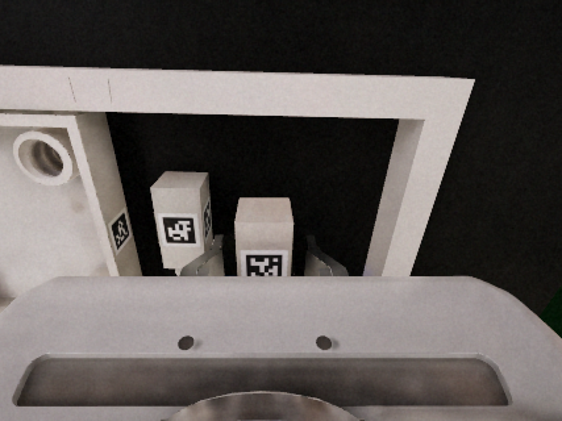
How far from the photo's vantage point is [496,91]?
0.595ft

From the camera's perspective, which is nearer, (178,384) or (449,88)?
(178,384)

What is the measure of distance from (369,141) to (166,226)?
145 mm

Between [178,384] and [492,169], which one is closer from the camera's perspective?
[178,384]

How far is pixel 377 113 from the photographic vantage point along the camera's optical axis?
15.4cm

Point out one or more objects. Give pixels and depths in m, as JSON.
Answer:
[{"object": "white leg", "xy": [266, 236], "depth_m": 0.145}]

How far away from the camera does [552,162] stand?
8.09 inches

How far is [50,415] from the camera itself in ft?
0.233

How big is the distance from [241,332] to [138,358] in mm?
34

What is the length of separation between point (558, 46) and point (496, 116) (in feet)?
0.144

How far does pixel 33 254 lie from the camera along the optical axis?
20.9cm

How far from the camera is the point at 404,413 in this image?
0.247ft

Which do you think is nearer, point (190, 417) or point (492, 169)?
point (190, 417)

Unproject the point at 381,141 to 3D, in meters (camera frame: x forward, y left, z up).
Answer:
(0.192, -0.066, 0.046)

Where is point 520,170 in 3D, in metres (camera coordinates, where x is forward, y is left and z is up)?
(0.207, -0.167, 0.028)

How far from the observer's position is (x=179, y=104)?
5.73 inches

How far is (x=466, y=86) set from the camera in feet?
0.493
